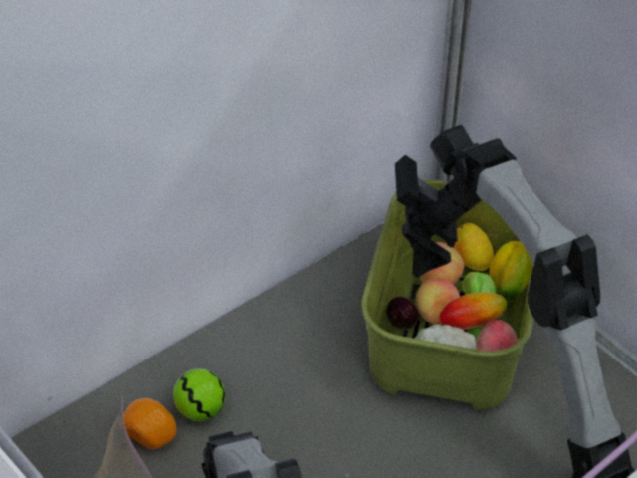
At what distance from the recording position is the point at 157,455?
246.2 cm

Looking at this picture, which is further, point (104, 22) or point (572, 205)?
point (572, 205)

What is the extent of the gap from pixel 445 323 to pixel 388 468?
0.272 metres

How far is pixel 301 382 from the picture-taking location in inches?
101.26

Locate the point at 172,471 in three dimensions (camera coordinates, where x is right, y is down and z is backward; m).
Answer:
(-0.233, 0.372, -2.440)

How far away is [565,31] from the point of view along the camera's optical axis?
2.435 m

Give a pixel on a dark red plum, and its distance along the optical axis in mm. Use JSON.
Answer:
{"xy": [400, 309], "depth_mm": 2599}

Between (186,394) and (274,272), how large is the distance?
1.146 feet

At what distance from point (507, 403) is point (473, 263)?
280mm

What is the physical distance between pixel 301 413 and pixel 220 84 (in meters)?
0.575

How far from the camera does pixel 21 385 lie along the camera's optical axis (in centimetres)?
242.9

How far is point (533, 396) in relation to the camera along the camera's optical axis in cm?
255.7

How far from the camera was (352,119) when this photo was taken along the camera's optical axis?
261.3 centimetres

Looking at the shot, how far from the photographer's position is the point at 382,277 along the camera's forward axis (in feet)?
8.586

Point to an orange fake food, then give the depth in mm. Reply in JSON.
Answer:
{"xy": [157, 428], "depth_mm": 2430}

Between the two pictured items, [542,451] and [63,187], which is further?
[542,451]

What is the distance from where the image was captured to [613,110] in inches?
95.73

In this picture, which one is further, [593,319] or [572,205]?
[572,205]

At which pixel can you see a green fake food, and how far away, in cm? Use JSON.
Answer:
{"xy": [200, 396], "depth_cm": 245.7}

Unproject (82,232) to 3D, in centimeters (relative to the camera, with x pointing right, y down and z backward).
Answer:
(-35.9, -1.0, -231.5)
